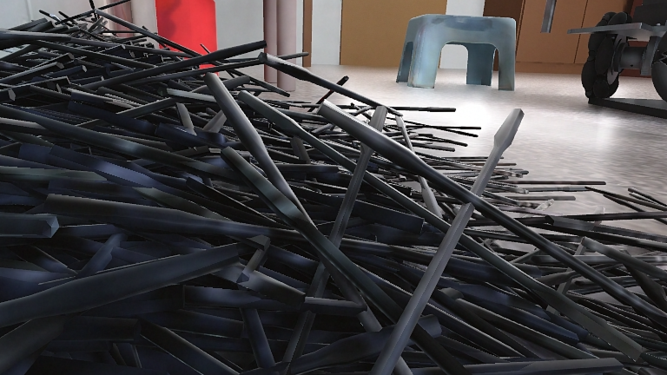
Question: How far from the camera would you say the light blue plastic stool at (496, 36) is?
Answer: 44.5 in

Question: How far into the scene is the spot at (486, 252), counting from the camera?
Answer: 3.7 in

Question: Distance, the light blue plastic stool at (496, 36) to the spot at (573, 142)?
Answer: 31.4 in

